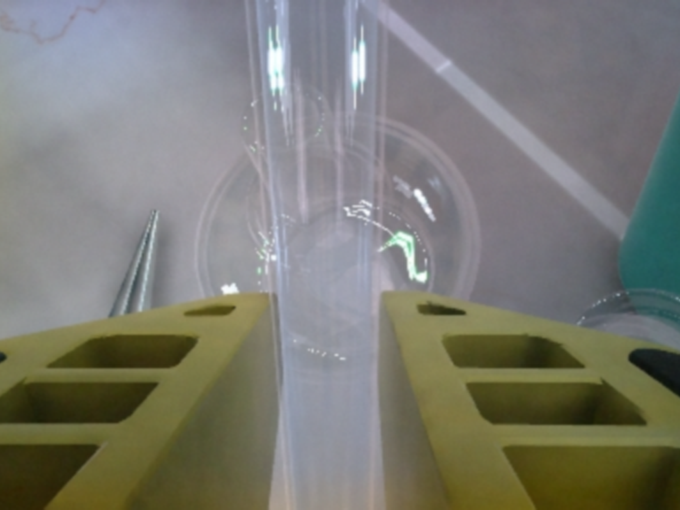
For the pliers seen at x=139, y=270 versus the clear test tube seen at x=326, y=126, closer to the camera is the clear test tube.
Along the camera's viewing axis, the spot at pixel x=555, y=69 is 252 mm out.
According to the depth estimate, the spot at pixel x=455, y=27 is 270 mm from the camera.
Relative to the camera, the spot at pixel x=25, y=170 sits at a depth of 278 mm.
